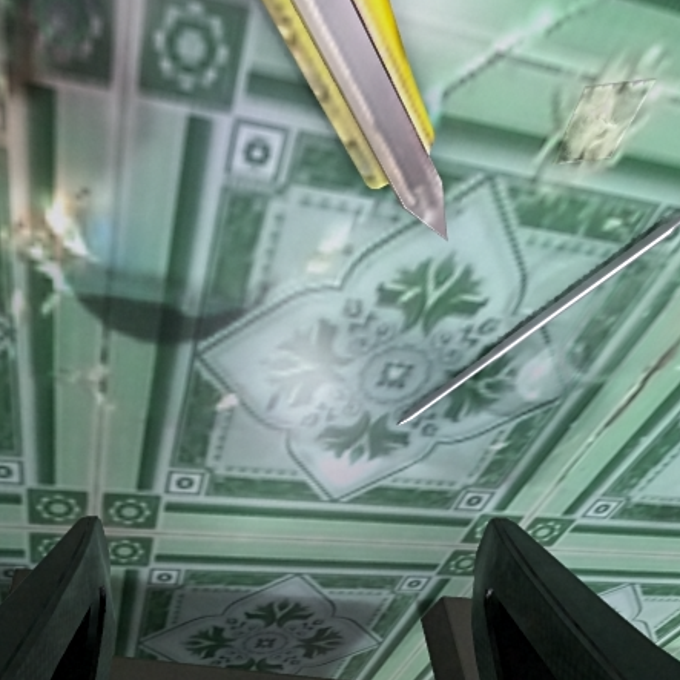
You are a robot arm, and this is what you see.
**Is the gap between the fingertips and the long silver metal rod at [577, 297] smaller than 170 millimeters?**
No

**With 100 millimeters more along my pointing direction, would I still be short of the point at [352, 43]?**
Yes

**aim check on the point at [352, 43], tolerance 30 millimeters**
No

